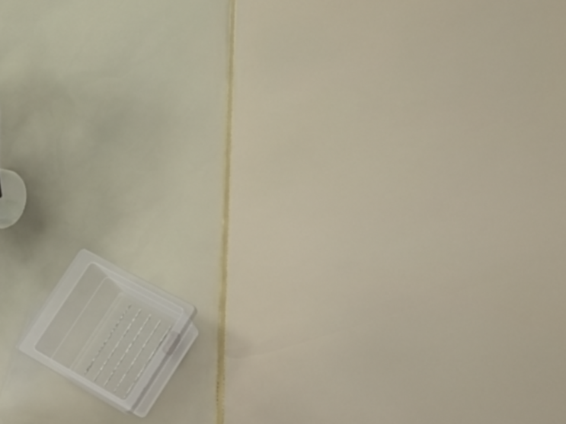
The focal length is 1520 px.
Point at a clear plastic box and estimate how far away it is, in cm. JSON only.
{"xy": [134, 362], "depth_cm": 120.6}
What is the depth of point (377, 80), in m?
1.26
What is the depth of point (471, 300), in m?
1.14
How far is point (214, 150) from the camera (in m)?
1.28
